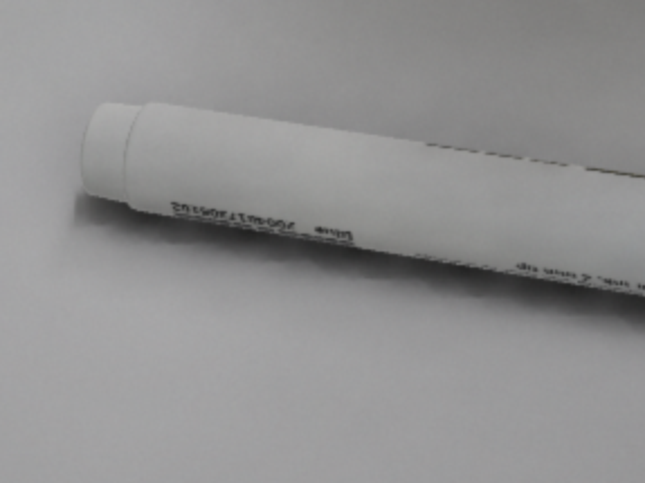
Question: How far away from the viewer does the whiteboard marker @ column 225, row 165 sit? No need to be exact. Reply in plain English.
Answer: About 46 cm.

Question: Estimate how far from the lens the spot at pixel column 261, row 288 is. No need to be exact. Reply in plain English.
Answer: It's 47 cm away.

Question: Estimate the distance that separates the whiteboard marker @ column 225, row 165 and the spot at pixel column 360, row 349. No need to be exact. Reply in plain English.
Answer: 3 cm or so.

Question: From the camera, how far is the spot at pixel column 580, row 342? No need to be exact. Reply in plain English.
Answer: About 45 cm.

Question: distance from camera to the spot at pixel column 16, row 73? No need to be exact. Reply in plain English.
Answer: Estimated at 50 cm.

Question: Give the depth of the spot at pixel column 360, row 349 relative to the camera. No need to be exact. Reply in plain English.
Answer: 46 cm or so.

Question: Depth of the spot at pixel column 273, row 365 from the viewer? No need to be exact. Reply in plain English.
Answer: Somewhere near 45 cm.

